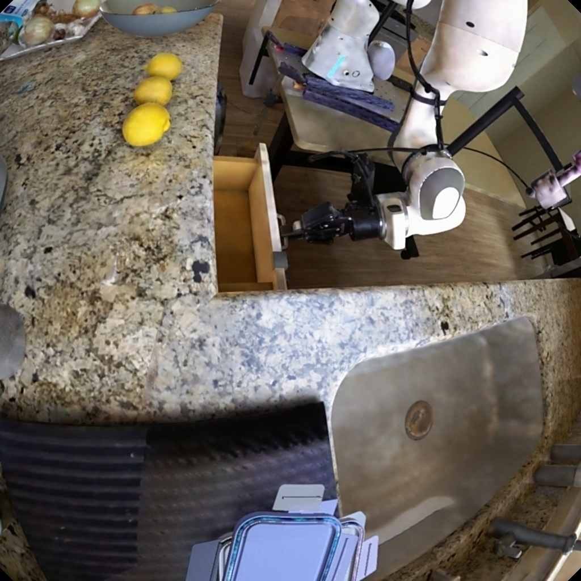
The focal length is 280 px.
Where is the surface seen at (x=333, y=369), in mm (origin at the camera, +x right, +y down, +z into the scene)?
(53, 96, 327)

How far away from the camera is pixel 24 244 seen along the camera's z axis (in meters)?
0.230

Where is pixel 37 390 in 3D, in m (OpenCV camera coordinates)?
(-0.277, 0.109, 0.198)

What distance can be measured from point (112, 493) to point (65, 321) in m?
0.190

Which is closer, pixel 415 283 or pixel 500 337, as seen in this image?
pixel 500 337

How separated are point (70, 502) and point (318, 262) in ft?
4.583

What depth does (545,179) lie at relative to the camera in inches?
6.89

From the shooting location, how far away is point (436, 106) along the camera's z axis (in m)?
0.334

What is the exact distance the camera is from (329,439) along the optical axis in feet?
0.983

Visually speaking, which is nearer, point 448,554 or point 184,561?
point 184,561

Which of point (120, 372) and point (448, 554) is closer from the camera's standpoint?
point (120, 372)

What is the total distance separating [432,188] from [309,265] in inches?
42.10

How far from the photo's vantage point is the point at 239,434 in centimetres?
25.4

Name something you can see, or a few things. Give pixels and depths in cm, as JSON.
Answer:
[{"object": "dark grey cylinder", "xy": [558, 450], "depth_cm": 46.3}, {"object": "yellow lemon", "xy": [145, 129], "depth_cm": 28.5}]

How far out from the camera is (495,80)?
0.198 metres

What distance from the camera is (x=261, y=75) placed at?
1.505 meters

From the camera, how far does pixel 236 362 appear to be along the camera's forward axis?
290 millimetres

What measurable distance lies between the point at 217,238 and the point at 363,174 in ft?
0.944
